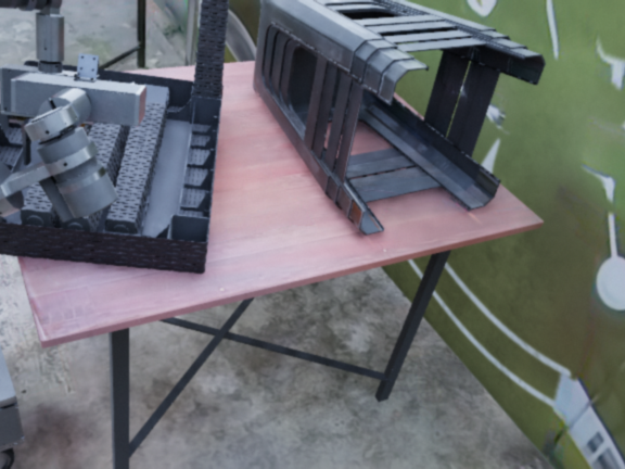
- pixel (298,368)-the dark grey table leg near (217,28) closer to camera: The dark grey table leg near (217,28)
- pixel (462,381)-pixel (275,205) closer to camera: Pixel (275,205)
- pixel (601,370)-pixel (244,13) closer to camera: Pixel (601,370)
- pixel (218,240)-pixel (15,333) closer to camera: Pixel (218,240)
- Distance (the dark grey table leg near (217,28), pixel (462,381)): 1.3 m
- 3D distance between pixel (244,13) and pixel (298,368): 1.6 m
